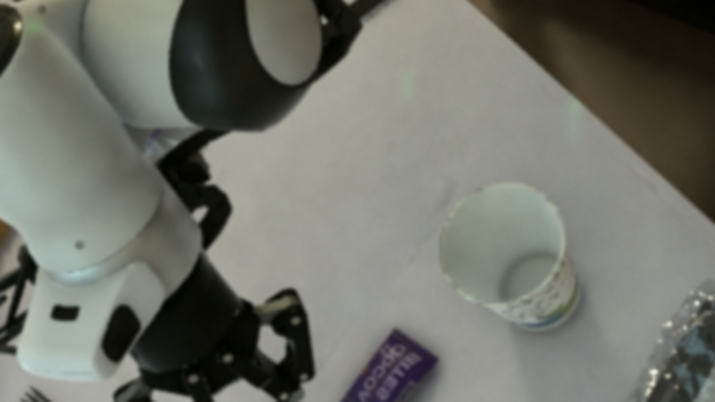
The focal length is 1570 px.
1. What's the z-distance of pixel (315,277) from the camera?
1192 mm
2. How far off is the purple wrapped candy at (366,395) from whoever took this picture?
1127 mm
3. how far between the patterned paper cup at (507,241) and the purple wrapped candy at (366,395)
151 mm
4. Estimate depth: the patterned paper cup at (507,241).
1108 mm
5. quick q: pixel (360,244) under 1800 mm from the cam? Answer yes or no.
Yes
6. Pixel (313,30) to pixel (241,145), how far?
404 mm
